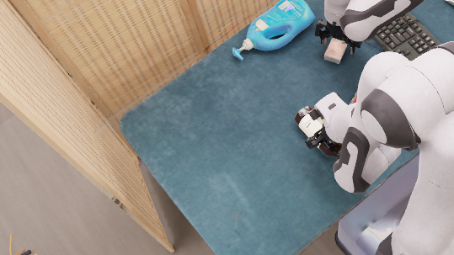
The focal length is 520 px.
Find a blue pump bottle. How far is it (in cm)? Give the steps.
Position in the image: (285, 9)
Opposite edges: (252, 45), (307, 3)
Size in pixels = √((307 − 252)² + (45 − 3)²) = 69 px
Real size ≈ 22.6 cm
Depth = focal length × real size ÷ size in pixels = 520 × 22.6 ÷ 69 = 170.3 cm
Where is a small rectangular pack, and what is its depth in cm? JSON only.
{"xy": [334, 54], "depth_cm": 164.8}
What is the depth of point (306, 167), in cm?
153.2
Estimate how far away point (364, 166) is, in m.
1.15
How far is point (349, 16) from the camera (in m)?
1.32
